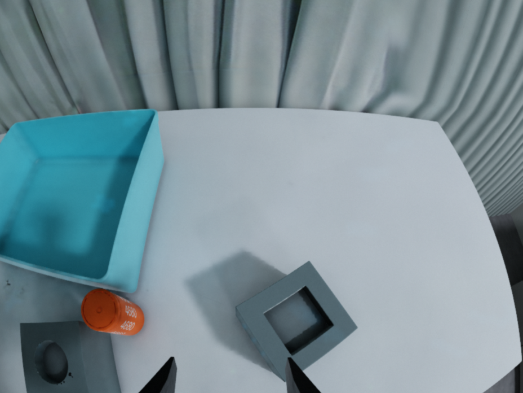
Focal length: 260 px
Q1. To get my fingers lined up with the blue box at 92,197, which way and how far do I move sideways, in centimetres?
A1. Left by 23.7 cm.

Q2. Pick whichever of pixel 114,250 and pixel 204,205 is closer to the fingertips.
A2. Pixel 114,250.

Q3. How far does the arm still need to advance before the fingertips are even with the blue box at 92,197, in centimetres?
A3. 29.5 cm.

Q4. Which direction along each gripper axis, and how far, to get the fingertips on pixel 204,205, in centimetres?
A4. Left by 4.4 cm / down by 2.1 cm / forward by 28.9 cm.

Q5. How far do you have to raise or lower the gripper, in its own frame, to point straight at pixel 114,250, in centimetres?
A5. Down by 1.5 cm.

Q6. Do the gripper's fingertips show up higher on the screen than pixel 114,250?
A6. No.

